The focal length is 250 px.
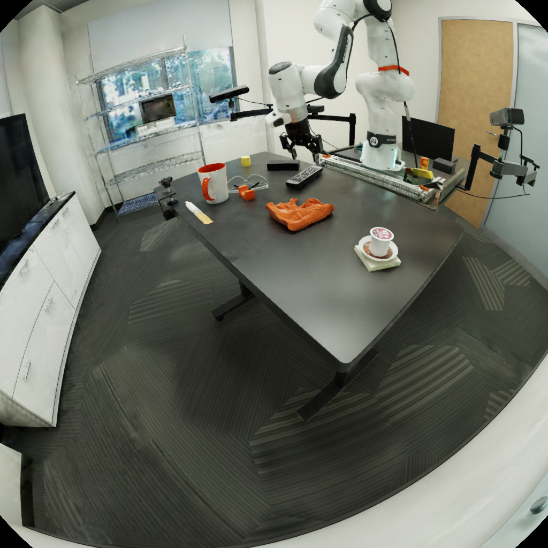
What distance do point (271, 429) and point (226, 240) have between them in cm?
85.3

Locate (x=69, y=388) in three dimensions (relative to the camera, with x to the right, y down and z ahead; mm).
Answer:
(-1250, 703, 1068)

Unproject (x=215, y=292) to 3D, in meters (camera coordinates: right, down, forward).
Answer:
(-0.384, 0.126, 1.633)

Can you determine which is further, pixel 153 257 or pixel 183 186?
pixel 153 257

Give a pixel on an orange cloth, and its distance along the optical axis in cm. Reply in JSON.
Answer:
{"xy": [283, 210], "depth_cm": 62.9}

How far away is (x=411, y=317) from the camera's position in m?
1.350

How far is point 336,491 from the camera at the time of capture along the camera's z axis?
28.39 inches

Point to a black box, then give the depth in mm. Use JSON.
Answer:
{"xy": [272, 165], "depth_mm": 935}

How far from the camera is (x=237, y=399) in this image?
42.55 inches

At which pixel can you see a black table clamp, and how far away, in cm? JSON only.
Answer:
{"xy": [164, 193], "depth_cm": 76.4}

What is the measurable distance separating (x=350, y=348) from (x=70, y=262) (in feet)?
7.039

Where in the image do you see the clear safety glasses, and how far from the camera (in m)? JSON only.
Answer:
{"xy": [255, 179], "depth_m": 0.836}

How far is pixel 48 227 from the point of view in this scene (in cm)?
130.0

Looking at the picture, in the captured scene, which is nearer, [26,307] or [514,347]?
[26,307]

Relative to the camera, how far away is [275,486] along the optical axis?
76.3cm

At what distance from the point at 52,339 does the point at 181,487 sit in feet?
3.971

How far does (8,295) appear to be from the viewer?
0.819m

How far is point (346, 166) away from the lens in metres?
0.959

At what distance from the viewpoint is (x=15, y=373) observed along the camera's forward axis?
72.0 centimetres

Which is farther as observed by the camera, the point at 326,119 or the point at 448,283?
the point at 448,283

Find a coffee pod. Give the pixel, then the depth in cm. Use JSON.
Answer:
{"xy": [381, 245], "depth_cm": 46.6}

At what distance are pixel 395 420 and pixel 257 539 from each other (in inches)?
31.10
